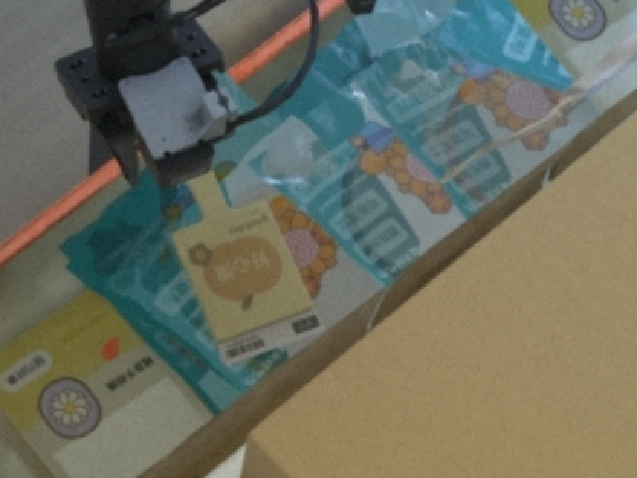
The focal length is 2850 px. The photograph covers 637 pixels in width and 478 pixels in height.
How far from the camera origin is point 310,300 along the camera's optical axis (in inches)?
80.62

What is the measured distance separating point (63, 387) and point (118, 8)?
0.300 meters

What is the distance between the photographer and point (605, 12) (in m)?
2.174

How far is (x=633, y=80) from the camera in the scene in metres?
2.155

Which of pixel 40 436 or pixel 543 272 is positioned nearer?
pixel 543 272

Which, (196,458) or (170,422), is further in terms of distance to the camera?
(170,422)

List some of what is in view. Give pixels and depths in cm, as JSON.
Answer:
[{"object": "cream paddle mirror", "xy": [237, 260], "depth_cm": 205.5}, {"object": "teal packet", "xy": [153, 216], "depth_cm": 207.7}]

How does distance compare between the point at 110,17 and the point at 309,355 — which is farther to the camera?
the point at 110,17

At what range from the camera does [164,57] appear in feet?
6.297

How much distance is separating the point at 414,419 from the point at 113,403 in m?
0.594

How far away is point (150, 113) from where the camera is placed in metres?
1.892

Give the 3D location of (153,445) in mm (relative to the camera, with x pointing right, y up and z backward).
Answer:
(-116, -146, -2016)

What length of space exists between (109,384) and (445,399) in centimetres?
60.0

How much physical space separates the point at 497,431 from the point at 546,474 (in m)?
0.034

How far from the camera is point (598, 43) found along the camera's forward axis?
2163 millimetres

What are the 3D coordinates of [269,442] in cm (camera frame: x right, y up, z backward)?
(-2.5, -10.4, -145.4)

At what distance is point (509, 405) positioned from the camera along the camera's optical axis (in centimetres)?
147.5

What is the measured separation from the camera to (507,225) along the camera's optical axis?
1518 millimetres
